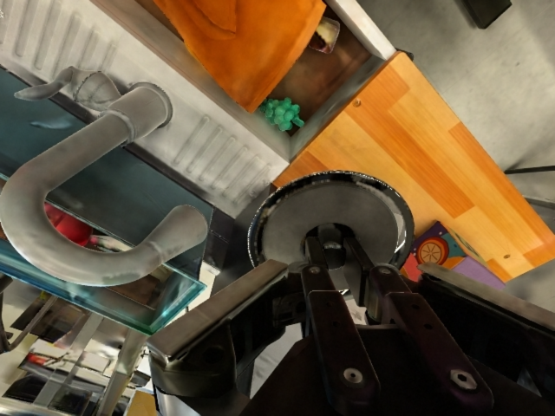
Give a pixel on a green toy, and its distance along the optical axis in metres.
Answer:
(280,117), 0.375 metres

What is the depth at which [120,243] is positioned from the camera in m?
0.244

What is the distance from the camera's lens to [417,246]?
1.277ft

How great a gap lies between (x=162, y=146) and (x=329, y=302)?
31.3cm

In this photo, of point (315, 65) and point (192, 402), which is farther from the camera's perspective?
point (315, 65)

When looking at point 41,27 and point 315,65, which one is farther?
point 315,65

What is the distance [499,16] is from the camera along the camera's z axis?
0.689m

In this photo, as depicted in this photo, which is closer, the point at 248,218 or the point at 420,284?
the point at 420,284

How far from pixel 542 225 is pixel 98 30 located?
0.585m

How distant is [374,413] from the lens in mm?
63

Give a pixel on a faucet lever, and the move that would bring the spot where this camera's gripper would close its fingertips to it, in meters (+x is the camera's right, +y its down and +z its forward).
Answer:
(44,90), offset (-0.212, -0.116, 0.051)

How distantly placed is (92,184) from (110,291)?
107 millimetres

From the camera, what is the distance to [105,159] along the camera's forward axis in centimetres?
26.2

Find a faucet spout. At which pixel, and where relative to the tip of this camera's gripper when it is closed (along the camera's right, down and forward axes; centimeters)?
(16, 209), offset (-16.8, -2.4, -1.9)

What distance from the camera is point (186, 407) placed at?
0.237 ft

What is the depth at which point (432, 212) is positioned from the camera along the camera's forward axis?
1.248 ft

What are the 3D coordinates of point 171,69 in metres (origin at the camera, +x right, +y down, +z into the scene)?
(-0.111, -0.144, 0.292)

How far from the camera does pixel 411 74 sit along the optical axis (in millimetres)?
285

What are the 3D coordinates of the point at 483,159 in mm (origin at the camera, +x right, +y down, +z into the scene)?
(245, -58, 334)

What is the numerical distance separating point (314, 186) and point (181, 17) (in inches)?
9.30
